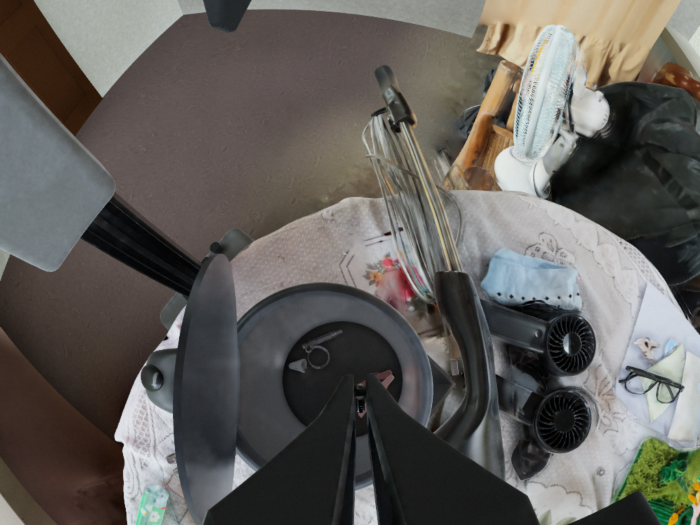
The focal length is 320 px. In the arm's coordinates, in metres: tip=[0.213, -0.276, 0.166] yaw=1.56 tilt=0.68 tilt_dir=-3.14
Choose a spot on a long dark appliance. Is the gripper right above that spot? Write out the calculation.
Long dark appliance: pixel (466, 424)
Where the gripper would land: (359, 376)
Gap right in the picture ≈ 0.099 m
Gap up in the picture ≈ -0.055 m
Picture right, in the arm's axes = (cos(yaw), sin(yaw)) = (cos(1.56), sin(1.56)) = (0.011, 1.000)
Picture up, in the arm's axes = (-sin(yaw), cos(yaw)) = (-1.000, 0.011)
Move = gap right · picture right + gap up · picture up = 0.099 · (0.011, 1.000) + (-0.055) · (-1.000, 0.011) = (0.056, 0.098) m
Target = tip + move = (0.213, -0.276) + (0.056, 0.098) = (0.269, -0.178) m
Length of the move = √(0.056² + 0.098²) = 0.113 m
Lined up (within 0.02 m)? 0.113 ≥ 0.02, so no
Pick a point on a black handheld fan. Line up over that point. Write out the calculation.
Black handheld fan: pixel (573, 337)
Where the gripper would land: (359, 376)
Gap right in the picture ≈ 0.273 m
Gap up in the picture ≈ 0.016 m
Picture right, in the arm's axes = (cos(yaw), sin(yaw)) = (cos(1.56), sin(1.56)) = (0.011, 1.000)
Picture up, in the arm's axes = (-sin(yaw), cos(yaw)) = (-1.000, 0.011)
Move = gap right · picture right + gap up · picture up = 0.273 · (0.011, 1.000) + 0.016 · (-1.000, 0.011) = (-0.013, 0.273) m
Target = tip + move = (0.213, -0.276) + (-0.013, 0.273) = (0.200, -0.003) m
Length of the move = √((-0.013)² + 0.273²) = 0.273 m
Lined up before the move (within 0.02 m)? 0.273 ≥ 0.02, so no
